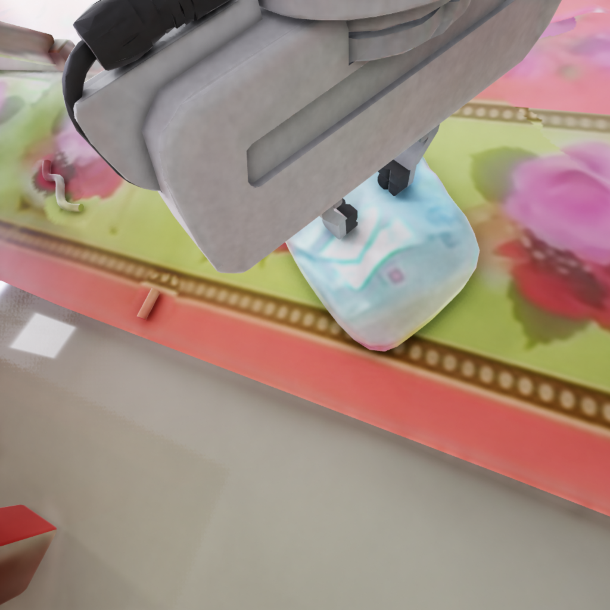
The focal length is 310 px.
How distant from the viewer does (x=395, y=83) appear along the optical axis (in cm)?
11.7

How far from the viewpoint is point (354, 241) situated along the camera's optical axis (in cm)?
19.4

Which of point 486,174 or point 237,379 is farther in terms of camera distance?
point 486,174

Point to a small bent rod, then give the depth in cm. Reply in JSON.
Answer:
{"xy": [59, 191], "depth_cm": 30.5}

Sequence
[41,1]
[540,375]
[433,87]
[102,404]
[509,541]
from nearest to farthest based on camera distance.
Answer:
[433,87] → [509,541] → [540,375] → [102,404] → [41,1]

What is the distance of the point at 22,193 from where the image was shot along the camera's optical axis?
0.32 meters

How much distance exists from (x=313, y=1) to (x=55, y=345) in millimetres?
282

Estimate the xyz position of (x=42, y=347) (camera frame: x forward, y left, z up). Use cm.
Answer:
(24.5, 20.9, -3.4)

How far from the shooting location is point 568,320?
0.618 ft

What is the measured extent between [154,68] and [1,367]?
28.4 cm

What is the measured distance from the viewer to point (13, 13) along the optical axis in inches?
19.63

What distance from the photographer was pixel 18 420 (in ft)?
0.74

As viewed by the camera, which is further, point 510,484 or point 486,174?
point 486,174

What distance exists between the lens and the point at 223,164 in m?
0.09

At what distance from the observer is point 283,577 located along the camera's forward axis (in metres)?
0.16

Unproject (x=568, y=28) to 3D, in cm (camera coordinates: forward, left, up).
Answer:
(28.2, -24.1, 25.3)

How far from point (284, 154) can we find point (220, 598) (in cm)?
22.1

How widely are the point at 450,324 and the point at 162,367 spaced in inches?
7.87
